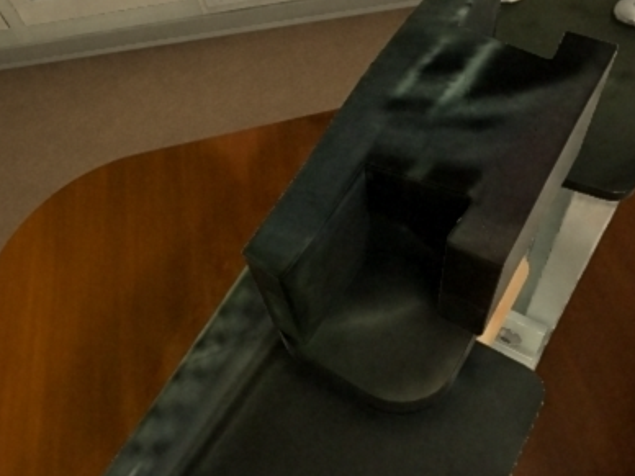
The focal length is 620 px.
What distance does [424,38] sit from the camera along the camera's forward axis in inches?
5.56

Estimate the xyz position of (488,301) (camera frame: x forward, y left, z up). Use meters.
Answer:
(0.128, -0.033, -0.012)

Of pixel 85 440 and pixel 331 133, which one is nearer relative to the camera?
pixel 331 133

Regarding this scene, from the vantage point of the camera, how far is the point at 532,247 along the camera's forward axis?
31.9 centimetres

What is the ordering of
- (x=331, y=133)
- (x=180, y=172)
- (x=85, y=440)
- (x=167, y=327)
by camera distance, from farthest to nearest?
(x=180, y=172)
(x=167, y=327)
(x=85, y=440)
(x=331, y=133)

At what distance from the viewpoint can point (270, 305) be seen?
13.6 cm

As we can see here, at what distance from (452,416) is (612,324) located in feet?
1.060

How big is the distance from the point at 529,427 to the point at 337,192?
2.69 inches

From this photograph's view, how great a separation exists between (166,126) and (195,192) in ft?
3.798

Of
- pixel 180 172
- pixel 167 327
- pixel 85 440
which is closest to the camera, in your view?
pixel 85 440

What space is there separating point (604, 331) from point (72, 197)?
423 millimetres

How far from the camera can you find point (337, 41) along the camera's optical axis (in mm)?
1691

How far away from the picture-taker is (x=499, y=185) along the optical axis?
121 mm

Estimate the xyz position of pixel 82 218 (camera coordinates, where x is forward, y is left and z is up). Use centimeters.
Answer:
(51.9, 20.3, 1.7)

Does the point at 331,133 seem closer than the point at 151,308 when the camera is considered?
Yes

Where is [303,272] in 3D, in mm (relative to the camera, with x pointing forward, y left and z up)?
(123, 3, -7)

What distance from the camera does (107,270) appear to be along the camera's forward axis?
490 mm

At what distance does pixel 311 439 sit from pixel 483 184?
0.070 m

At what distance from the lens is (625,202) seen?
471mm

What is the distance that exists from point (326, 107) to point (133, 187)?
1.101 meters

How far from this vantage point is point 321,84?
1.619 m

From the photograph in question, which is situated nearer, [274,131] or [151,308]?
[151,308]

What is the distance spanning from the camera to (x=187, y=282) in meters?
0.477
